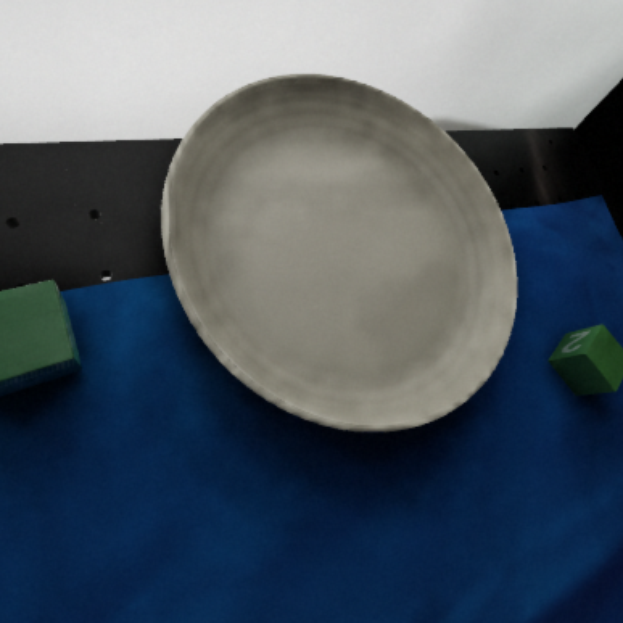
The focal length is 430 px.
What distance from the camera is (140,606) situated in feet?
0.598

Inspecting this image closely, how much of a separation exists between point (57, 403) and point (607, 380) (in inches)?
10.98

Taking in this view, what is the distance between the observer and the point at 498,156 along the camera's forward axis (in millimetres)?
315

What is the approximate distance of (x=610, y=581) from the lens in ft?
0.818

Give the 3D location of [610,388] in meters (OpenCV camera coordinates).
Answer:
(0.180, 0.044, 0.249)

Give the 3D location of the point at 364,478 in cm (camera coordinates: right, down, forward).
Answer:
(2.8, 7.6, 21.9)

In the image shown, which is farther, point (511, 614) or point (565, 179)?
point (565, 179)

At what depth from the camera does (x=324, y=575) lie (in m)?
0.204

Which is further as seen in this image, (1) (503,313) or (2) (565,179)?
(2) (565,179)

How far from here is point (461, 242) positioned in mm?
269

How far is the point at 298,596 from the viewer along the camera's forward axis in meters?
0.199

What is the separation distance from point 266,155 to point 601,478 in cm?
28.1

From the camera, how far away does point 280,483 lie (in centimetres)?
20.6

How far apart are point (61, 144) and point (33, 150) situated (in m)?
0.012

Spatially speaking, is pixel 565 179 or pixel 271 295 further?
pixel 565 179

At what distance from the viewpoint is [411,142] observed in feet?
0.883

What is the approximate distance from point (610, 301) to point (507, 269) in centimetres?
12.9
